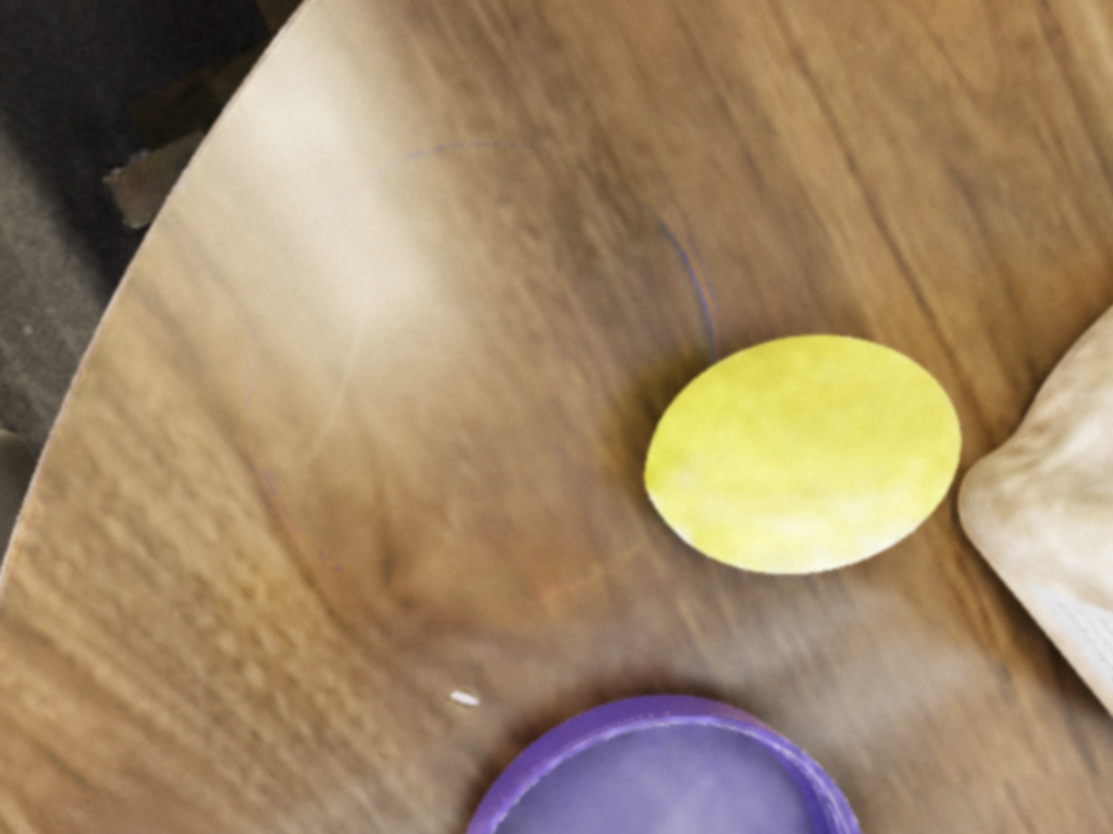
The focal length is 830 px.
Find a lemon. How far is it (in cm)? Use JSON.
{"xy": [760, 455], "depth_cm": 14.4}
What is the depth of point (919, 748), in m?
0.204
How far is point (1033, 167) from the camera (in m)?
0.190
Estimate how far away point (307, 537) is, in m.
0.174
